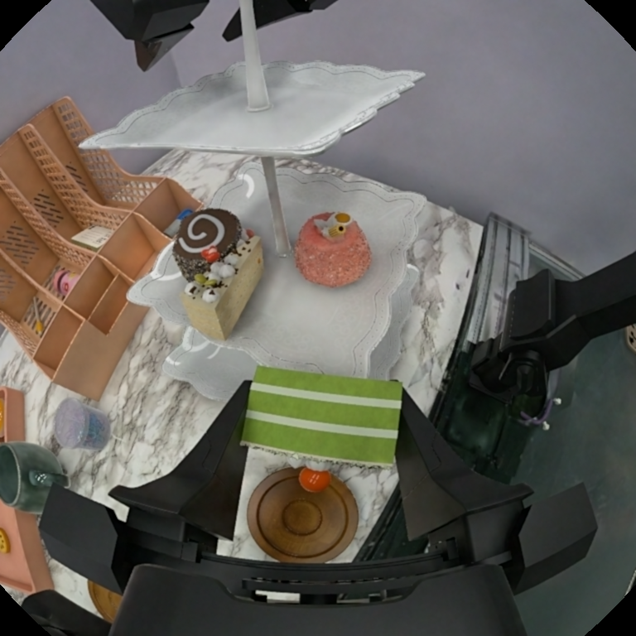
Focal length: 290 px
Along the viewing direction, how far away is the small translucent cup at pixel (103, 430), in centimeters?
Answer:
26.0 centimeters
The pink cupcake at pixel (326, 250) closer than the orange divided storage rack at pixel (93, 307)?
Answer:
yes
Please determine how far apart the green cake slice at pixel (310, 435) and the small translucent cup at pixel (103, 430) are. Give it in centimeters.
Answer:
31.2 centimeters
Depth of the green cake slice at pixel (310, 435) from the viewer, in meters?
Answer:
0.106 meters
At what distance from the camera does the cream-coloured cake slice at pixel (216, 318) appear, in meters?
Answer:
0.156 meters
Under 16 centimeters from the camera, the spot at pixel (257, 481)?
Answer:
no
